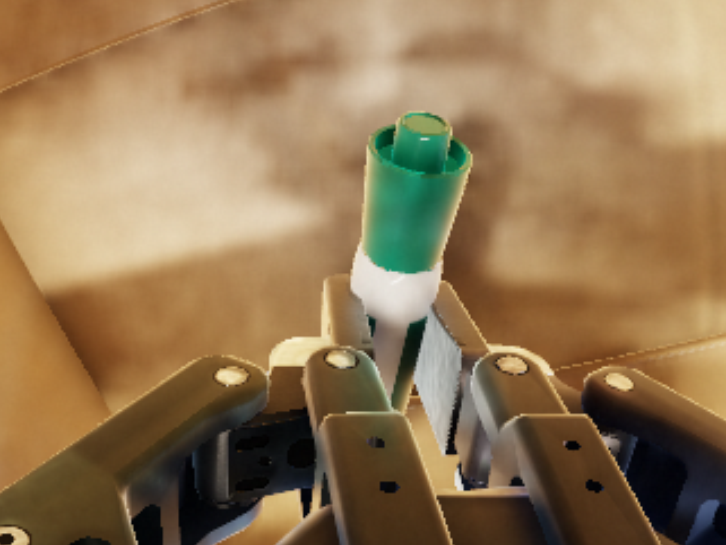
Query: Depth difference? the point at (681,177) vs. the point at (206,525).
Options: 5 centimeters | 8 centimeters | 4 centimeters
Result: 5 centimeters
Query: What's the distance to the point at (139,335) from the camera position?
Options: 20 centimeters | 12 centimeters | 32 centimeters | 52 centimeters
Result: 20 centimeters
Query: Work out how far the point at (636,125) is from the camera's viewpoint.
Options: 11 centimeters | 16 centimeters
Result: 16 centimeters
Query: Check: the point at (702,358) nearer than 11 centimeters to camera?
Options: Yes | No
Result: No
Query: Camera distance of the point at (564,209)?
Options: 8 centimeters | 18 centimeters
Result: 18 centimeters
Query: Give me the range from the camera to the point at (457,258).
Options: 18 centimeters | 4 centimeters | 39 centimeters | 9 centimeters
Result: 18 centimeters
Query: Please give distance of the point at (457,258) from the point at (564,209).
Options: 1 centimeter | 3 centimeters
Result: 3 centimeters
